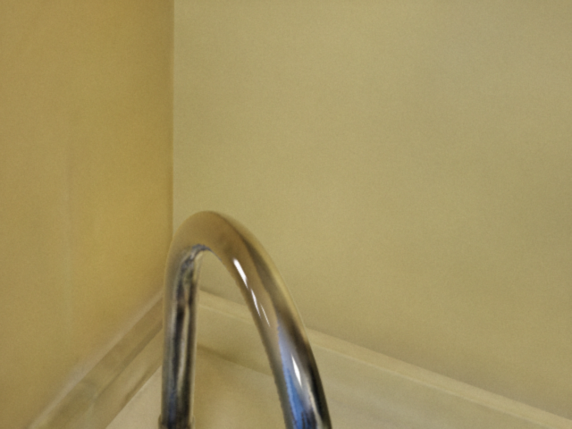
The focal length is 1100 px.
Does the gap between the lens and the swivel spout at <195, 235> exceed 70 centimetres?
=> no
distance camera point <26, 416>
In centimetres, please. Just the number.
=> 75.9
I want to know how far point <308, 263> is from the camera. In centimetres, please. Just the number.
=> 84.1
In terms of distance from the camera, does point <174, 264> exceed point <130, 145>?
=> no
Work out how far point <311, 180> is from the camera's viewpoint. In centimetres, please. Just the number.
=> 80.1
